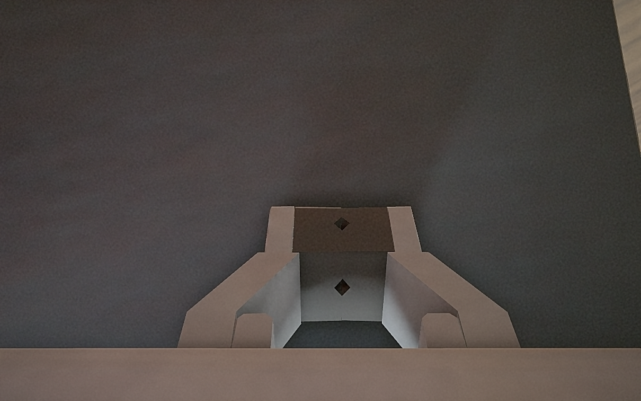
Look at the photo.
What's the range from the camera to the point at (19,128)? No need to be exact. It's roughly 14cm from the lens.
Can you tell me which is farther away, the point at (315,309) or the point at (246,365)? The point at (315,309) is the more distant one.
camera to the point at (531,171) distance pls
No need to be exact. Close to 14cm.
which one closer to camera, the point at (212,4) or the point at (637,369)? the point at (637,369)
